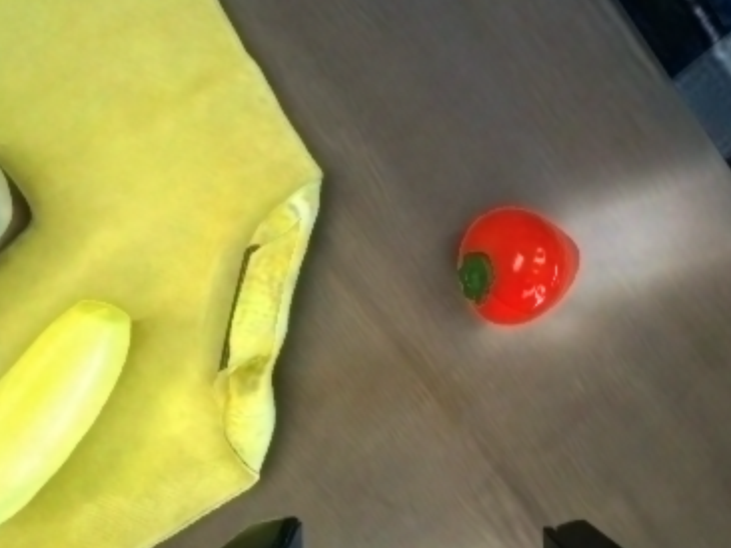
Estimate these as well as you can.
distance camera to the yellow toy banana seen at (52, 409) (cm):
12.8
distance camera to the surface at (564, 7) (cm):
16.0
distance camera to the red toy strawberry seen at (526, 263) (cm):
10.7
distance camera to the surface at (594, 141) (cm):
15.1
